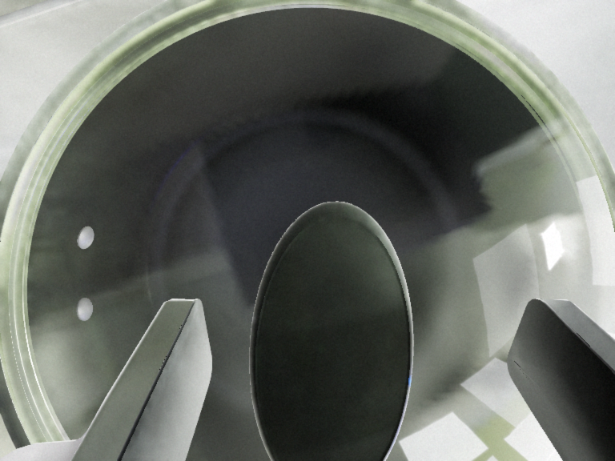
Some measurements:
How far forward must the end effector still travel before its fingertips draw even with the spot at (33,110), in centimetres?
Approximately 15.2cm.
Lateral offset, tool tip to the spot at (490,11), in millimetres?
Estimate: 121mm right.
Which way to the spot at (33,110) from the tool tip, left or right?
I'm going with left.
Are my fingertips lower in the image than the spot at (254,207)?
Yes.
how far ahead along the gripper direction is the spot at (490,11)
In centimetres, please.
Approximately 22.8cm.
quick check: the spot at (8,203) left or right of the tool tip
Left, as far as I can tell.
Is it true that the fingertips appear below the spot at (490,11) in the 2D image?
Yes.
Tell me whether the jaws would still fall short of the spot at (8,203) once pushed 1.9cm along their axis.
Yes.
